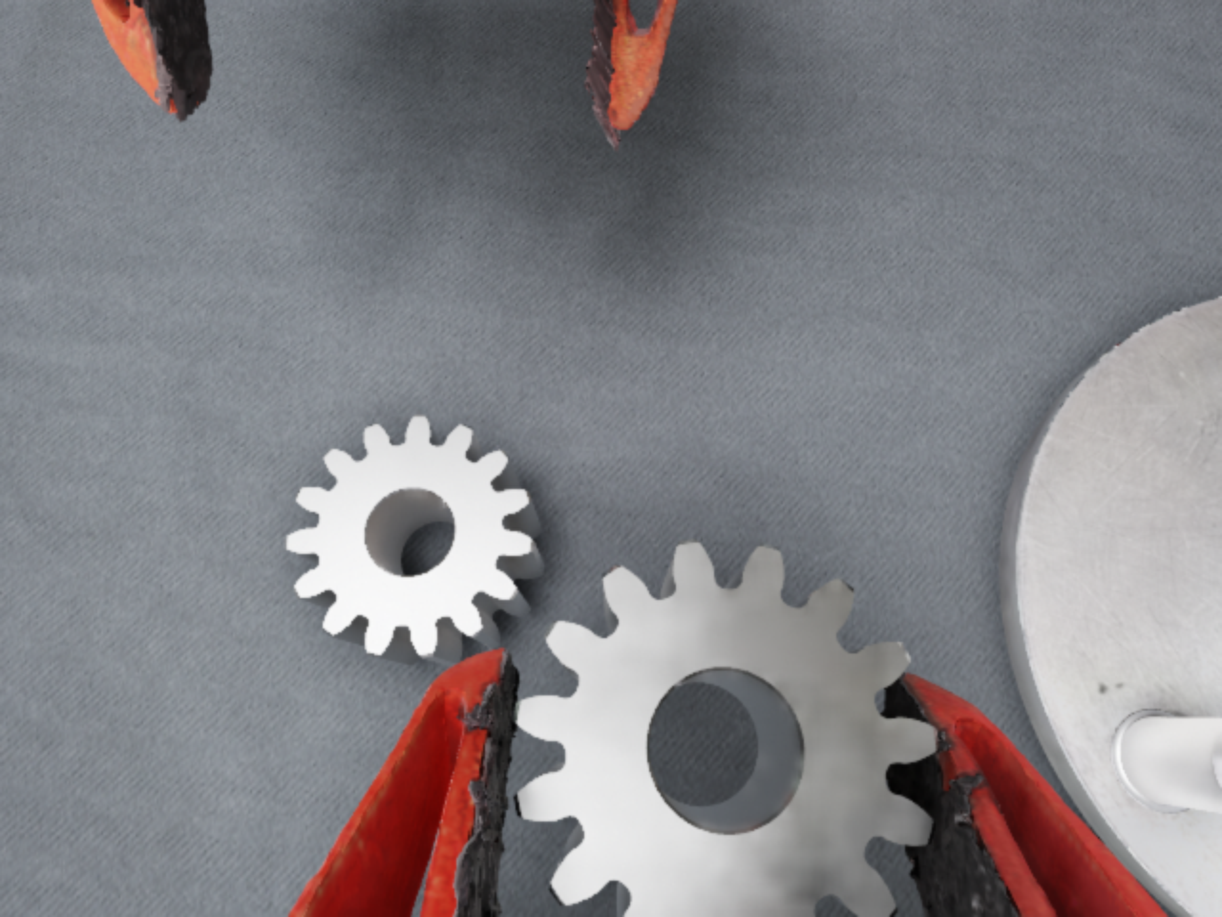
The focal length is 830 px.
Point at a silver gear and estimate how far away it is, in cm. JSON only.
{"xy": [793, 864], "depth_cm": 7.8}
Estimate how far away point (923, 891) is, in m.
0.083
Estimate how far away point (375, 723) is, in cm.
15.7
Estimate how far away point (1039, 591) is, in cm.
15.7
